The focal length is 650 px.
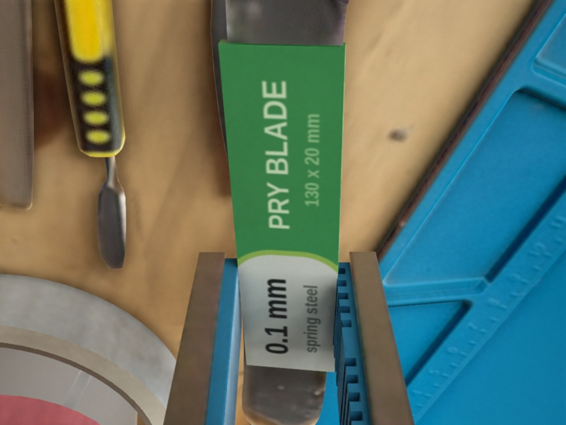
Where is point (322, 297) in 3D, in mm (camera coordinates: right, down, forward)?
(9, 19, 144)

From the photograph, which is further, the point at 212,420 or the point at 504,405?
the point at 504,405

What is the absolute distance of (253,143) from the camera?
12.3 cm

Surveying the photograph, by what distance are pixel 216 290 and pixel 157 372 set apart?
0.060m

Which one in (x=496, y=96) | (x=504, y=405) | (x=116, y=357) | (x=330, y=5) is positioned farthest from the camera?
(x=504, y=405)

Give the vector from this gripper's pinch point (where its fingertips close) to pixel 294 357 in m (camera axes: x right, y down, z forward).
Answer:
(0.002, 0.016, 0.005)

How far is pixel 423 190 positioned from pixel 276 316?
47mm

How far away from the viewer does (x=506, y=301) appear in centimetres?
17.9

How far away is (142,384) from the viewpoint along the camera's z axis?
17.5 centimetres

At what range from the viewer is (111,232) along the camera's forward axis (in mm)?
164

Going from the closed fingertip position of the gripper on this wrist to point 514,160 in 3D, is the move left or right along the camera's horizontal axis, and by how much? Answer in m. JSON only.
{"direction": "right", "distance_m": 0.054}

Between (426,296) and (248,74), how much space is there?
9.2cm

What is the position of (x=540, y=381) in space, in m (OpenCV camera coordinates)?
(0.079, 0.052, 0.201)

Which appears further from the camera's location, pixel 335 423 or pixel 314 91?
pixel 335 423

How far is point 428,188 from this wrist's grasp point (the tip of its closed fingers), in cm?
4.2

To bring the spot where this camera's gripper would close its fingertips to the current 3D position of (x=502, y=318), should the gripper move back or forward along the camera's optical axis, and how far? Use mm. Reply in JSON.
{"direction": "forward", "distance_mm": 31}

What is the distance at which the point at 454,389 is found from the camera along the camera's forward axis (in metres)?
0.203

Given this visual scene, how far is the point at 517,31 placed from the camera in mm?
140

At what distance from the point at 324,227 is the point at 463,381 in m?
0.096

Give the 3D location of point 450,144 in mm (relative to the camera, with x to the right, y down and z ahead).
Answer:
(39, -16, 152)

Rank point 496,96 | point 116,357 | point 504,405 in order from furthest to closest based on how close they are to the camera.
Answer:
point 504,405
point 116,357
point 496,96

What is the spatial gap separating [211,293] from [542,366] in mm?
116

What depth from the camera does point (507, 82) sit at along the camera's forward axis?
0.468 feet

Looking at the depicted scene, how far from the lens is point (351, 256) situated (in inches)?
5.68

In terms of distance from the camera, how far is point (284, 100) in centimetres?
11.7

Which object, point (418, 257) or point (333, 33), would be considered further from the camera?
point (418, 257)

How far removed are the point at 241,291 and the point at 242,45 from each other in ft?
0.191
